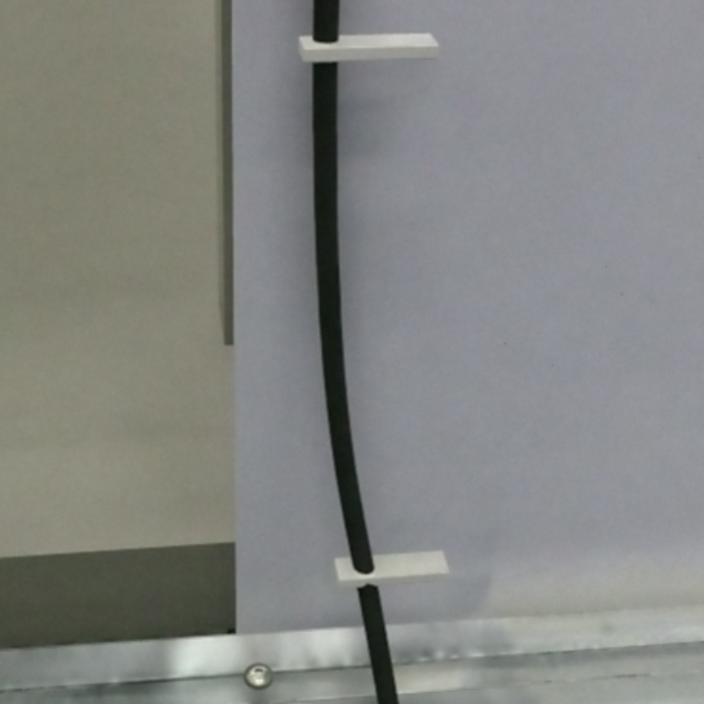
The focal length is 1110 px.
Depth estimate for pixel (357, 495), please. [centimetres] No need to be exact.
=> approx. 31 centimeters
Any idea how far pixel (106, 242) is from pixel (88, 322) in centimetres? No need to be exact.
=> approx. 8 centimeters
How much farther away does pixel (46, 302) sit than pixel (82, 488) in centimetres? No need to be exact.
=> approx. 11 centimeters
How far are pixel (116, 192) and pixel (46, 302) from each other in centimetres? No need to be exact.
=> approx. 13 centimeters
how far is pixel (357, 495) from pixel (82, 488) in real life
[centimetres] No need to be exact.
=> approx. 15 centimeters
